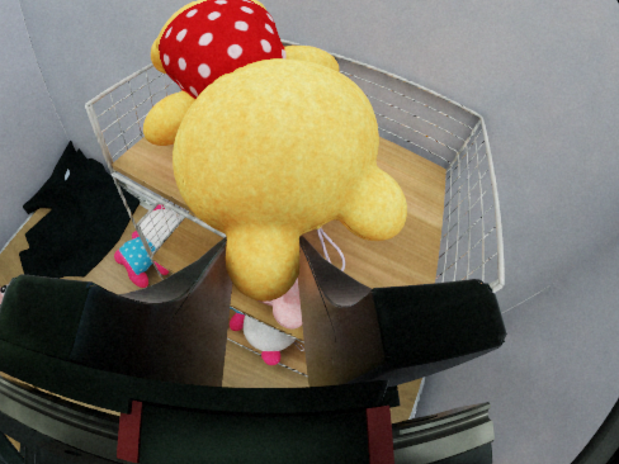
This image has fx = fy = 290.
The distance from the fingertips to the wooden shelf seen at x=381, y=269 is 0.103 meters.
